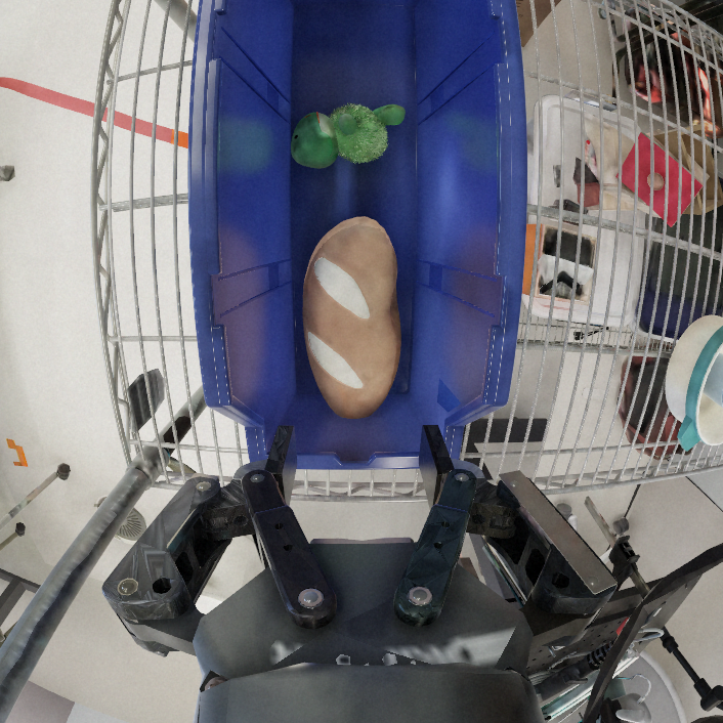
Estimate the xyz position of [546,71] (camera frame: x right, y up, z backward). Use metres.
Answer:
(0.522, 0.813, -0.802)

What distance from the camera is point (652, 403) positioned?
98.6 cm

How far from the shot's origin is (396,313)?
0.255 m

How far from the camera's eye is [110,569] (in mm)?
1339

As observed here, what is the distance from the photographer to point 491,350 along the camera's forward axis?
0.163 meters

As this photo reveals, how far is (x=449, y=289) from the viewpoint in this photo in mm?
221

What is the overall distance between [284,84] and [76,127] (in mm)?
1105

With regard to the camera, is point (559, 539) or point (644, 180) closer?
point (559, 539)

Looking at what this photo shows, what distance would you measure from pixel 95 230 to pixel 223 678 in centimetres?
32.3

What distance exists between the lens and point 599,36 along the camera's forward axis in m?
0.748

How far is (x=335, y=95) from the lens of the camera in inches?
9.27

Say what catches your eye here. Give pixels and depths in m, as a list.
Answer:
- green toy (331,134): 0.218 m

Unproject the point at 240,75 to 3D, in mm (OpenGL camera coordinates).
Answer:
(-57, 139, -148)

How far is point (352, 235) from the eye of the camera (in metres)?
0.234

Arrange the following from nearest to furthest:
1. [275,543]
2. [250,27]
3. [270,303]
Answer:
[275,543] → [250,27] → [270,303]

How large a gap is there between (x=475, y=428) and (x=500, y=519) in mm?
969

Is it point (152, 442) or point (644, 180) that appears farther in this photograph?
point (644, 180)

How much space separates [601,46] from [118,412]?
1.461 metres
